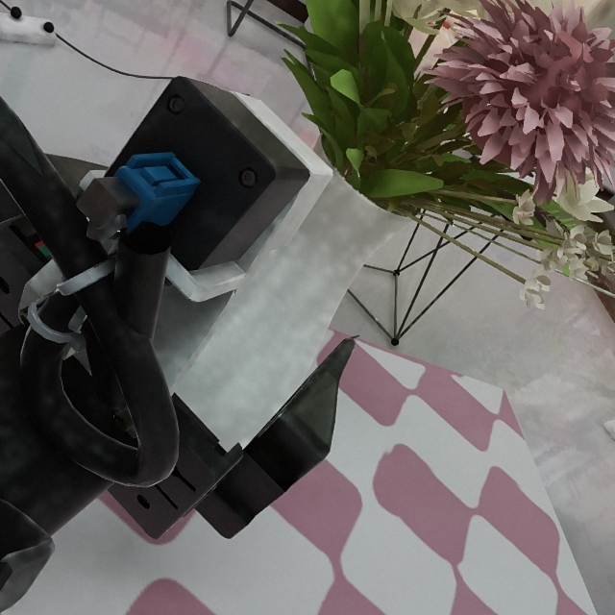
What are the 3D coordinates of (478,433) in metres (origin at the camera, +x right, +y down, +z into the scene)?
(0.158, 0.117, 0.589)

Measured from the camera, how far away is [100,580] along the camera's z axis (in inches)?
12.30

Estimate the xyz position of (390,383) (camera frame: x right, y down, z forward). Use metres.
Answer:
(0.073, 0.067, 0.560)

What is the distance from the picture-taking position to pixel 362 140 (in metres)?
0.257

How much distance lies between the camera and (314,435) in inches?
7.76

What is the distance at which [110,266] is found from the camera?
0.124 meters

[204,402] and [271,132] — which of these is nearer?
[271,132]

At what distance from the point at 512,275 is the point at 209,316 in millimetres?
107

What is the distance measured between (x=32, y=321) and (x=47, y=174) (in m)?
0.039

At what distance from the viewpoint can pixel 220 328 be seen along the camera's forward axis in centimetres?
31.6

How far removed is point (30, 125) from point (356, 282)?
1124mm

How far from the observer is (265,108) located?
0.163 m

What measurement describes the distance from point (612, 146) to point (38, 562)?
0.694 ft

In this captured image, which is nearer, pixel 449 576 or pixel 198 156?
pixel 198 156

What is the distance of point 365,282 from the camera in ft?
7.395

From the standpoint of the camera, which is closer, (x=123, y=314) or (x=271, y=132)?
(x=123, y=314)

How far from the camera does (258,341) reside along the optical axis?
0.315 meters
